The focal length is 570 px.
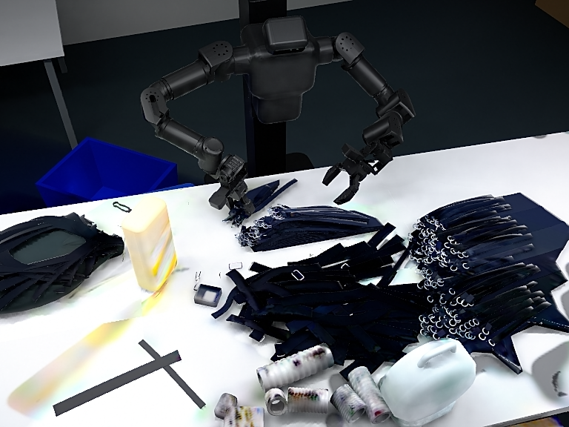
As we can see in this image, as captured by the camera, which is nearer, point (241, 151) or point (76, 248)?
point (76, 248)

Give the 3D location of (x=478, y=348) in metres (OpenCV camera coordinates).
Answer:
(0.586, 0.409, 1.736)

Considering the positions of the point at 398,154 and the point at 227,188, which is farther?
the point at 398,154

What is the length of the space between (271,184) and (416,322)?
783 millimetres

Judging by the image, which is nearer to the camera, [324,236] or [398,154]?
[324,236]

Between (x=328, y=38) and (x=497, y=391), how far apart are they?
133.3 centimetres

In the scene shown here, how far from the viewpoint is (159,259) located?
184.6 cm

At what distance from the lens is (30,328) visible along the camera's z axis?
1.80 meters

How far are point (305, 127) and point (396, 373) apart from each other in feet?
8.24

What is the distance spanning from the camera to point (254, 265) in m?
1.99

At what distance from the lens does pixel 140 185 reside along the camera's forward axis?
3197 mm

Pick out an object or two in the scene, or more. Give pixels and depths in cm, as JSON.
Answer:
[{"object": "white desk fan", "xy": [431, 395], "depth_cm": 144.0}, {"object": "cream rounded block", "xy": [150, 218], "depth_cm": 172.8}]

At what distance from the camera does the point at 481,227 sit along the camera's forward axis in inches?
79.02

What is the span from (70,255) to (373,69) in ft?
4.21

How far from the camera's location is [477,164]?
2.38 meters

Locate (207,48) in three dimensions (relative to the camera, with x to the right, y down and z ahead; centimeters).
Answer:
(-26.8, -57.6, 200.4)

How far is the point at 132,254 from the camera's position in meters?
1.79

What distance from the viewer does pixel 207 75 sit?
6.624 ft
